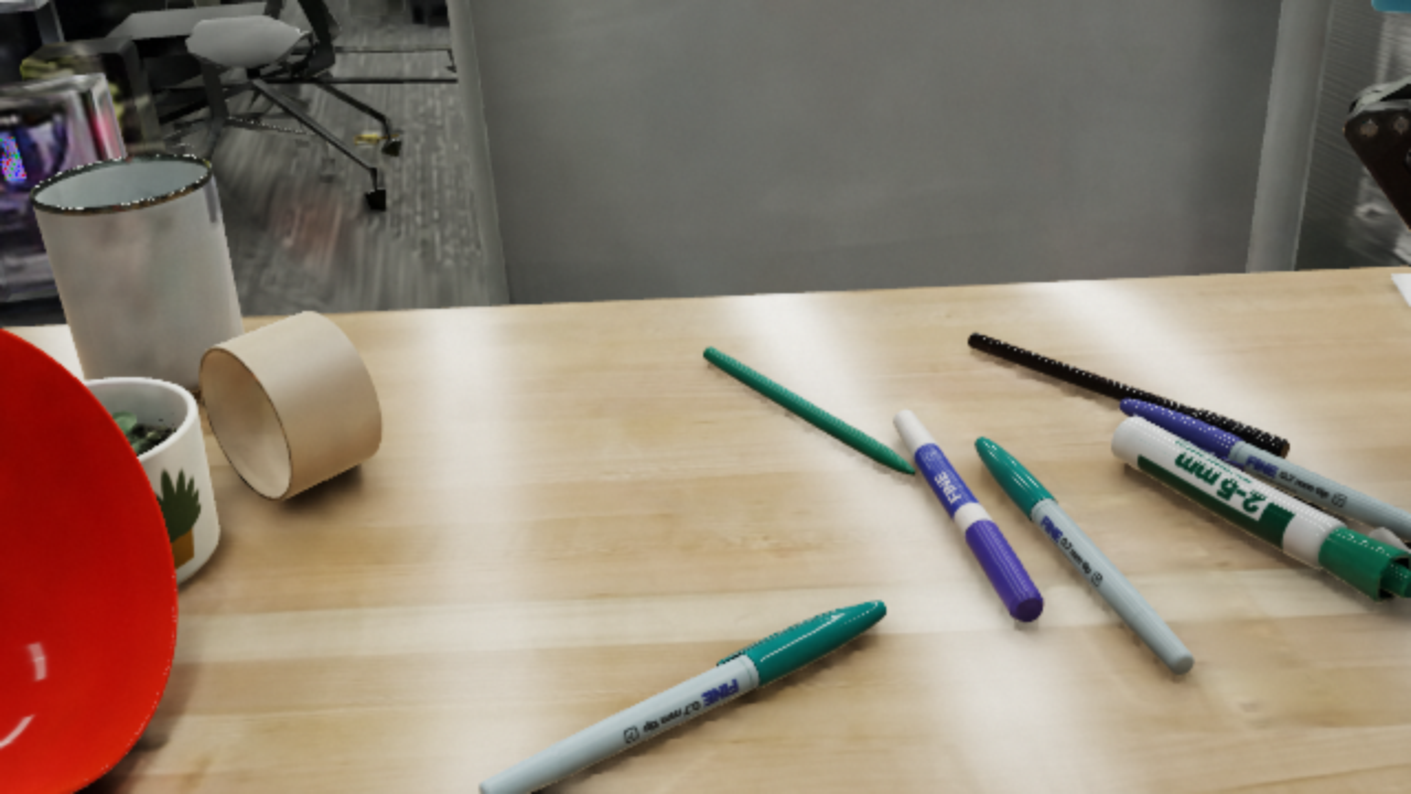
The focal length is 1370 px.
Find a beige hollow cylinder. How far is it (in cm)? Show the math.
Pixel: (274, 440)
Endpoints: (258, 330), (326, 479)
Size in pixels = √((326 - 258)² + (479 - 330)²) = 164 px
Real size ≈ 6.2 cm
Distance from the camera = focal length · real size / size in pixels = 1370 · 6.2 / 164 = 51.8 cm
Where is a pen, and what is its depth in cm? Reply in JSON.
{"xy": [1363, 508], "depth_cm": 47.7}
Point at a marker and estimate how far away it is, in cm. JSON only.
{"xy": [693, 691], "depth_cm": 40.4}
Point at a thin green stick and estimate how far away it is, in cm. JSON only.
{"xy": [887, 459], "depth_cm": 52.9}
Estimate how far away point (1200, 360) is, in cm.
60.3
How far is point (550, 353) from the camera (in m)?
0.642
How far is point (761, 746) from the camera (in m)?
0.397
